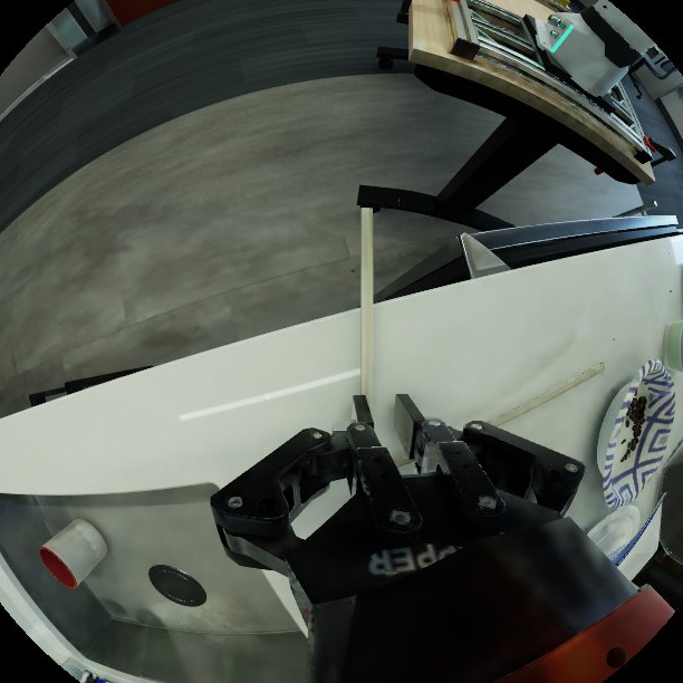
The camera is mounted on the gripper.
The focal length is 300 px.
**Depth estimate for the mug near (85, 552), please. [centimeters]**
It's roughly 26.2 centimeters from the lens.

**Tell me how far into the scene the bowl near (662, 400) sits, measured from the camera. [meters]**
Looks like 0.180 meters.

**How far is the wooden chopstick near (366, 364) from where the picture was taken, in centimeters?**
I'd estimate 17.7 centimeters.

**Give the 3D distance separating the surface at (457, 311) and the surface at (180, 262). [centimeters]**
It comes to 109.2 centimeters.

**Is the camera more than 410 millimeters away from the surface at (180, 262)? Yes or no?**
yes

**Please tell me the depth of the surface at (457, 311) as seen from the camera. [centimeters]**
It's about 18.4 centimeters away.

